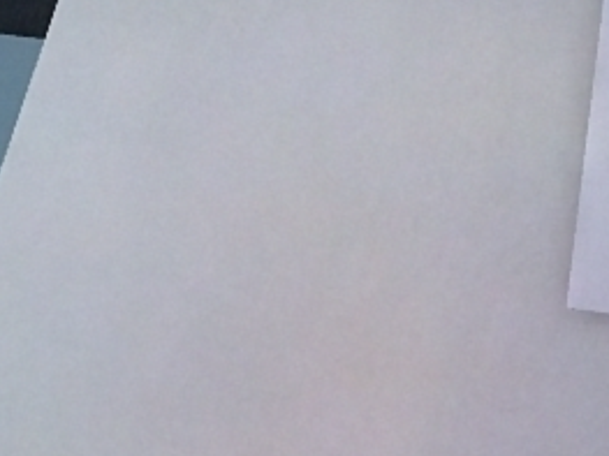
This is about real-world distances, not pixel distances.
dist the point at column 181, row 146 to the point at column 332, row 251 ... 2 inches
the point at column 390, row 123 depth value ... 9 inches
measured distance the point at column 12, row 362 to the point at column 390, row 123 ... 5 inches
